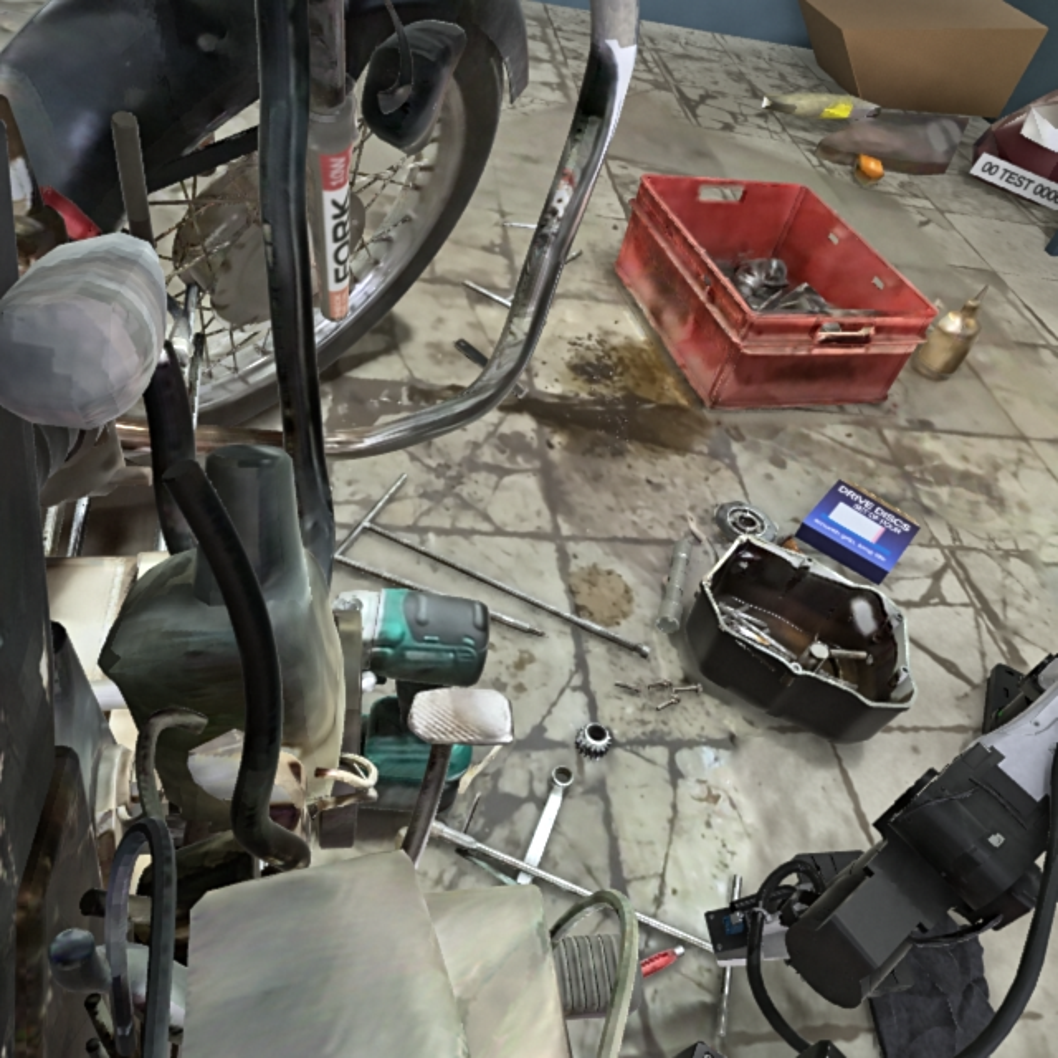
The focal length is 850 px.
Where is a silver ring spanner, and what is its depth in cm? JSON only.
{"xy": [543, 830], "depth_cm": 78.3}
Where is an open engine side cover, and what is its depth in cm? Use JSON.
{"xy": [819, 615], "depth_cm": 100.5}
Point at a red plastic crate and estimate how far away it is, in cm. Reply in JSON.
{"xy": [885, 326], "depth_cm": 129.8}
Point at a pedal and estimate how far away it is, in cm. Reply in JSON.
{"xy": [450, 711], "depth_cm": 50.0}
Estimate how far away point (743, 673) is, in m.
0.905
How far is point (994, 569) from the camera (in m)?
1.185
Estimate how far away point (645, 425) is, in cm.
125.5
